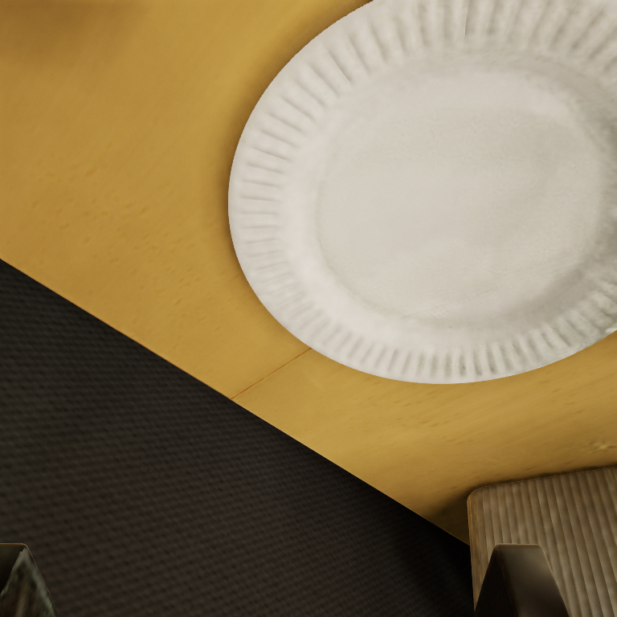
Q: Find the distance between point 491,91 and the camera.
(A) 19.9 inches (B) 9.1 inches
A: (B) 9.1 inches
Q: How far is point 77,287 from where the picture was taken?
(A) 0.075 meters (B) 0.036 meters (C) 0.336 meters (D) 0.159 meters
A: (C) 0.336 meters
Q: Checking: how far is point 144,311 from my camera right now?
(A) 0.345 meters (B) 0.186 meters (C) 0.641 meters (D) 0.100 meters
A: (A) 0.345 meters
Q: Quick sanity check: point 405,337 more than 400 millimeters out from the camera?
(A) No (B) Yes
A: (A) No
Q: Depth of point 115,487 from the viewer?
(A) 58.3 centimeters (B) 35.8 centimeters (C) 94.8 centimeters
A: (B) 35.8 centimeters
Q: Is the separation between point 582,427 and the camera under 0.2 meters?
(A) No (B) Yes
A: (A) No
